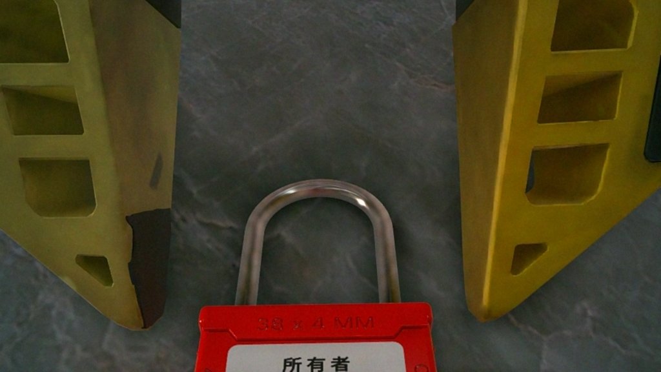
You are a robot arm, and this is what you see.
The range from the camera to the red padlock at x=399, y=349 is 10 cm.
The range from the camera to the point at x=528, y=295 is 10 cm.
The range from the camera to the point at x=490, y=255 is 10 cm.
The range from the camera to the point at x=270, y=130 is 16 cm.
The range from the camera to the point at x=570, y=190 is 11 cm.
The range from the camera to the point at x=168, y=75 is 13 cm.
